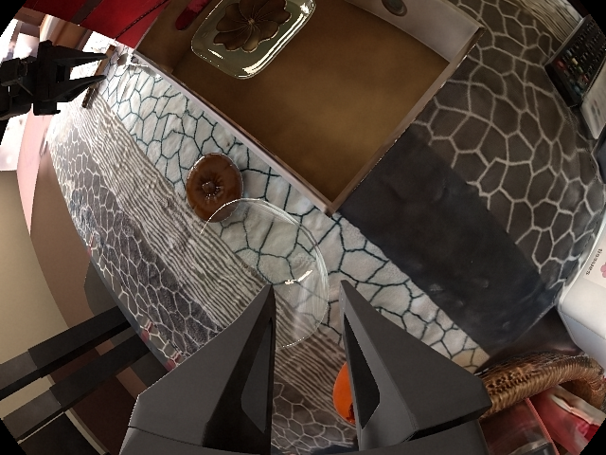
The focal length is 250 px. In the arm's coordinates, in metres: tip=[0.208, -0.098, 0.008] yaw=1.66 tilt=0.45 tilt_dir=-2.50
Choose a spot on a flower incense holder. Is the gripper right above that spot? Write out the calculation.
Flower incense holder: at (235, 35)
Where the gripper would land: (322, 266)
Gap right in the picture ~ -0.080 m
Gap up in the picture ~ 0.209 m
Picture right, in the arm's axes = (cos(yaw), sin(yaw)) = (cos(1.66), sin(1.66)) = (-0.089, 0.996)
Picture up, in the arm's axes = (-sin(yaw), cos(yaw)) = (-0.996, -0.089)
Move = gap right * picture right + gap up * picture up = -0.080 * (-0.089, 0.996) + 0.209 * (-0.996, -0.089) = (-0.201, -0.098) m
New position = tip + move = (0.208, -0.098) + (-0.201, -0.098) = (0.007, -0.196) m
Length of the move = sqrt((-0.201)**2 + (-0.098)**2) = 0.224 m
Lined up (within 0.02 m)? 0.224 >= 0.02, so no
